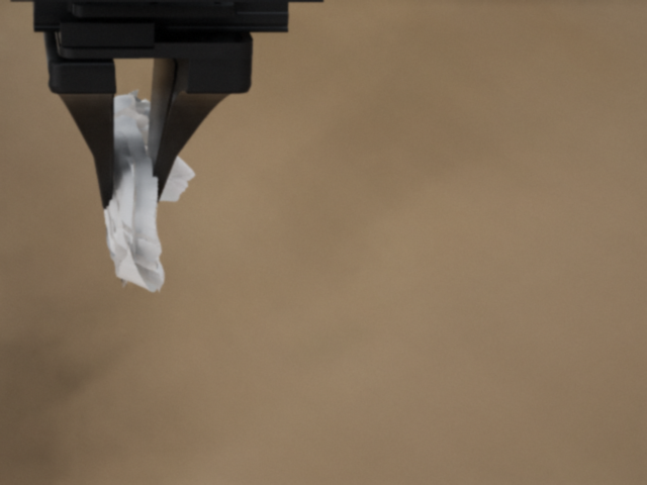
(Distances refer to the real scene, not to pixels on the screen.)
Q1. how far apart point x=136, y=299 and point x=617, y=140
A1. 23.9 cm

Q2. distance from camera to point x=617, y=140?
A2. 96.1 cm

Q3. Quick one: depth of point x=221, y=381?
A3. 85.0 cm

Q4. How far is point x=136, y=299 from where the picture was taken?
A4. 88.3 cm

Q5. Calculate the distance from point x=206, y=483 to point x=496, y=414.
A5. 12.1 cm

